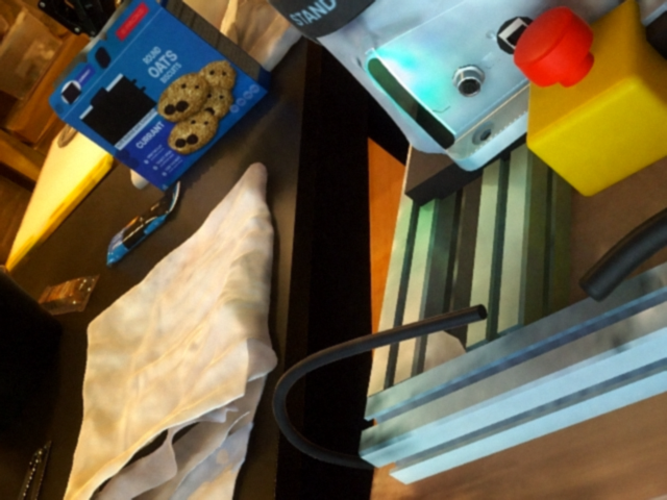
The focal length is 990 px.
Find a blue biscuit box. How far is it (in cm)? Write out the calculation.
Pixel: (159, 116)
Edge pixels: (94, 38), (218, 138)
Span in the image = √((218 − 94)² + (138 − 38)²) = 159 px
Actual span ≈ 17.2 cm
Depth = focal length × actual span / span in the image = 990 × 17.2 / 159 = 107.1 cm
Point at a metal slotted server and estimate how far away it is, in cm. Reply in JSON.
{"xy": [29, 480], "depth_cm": 98.0}
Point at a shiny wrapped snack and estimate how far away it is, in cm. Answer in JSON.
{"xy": [77, 295], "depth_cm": 117.0}
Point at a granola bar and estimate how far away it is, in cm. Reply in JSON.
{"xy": [164, 205], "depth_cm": 111.5}
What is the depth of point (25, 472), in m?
1.013
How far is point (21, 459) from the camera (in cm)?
104.5
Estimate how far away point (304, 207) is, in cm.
86.1
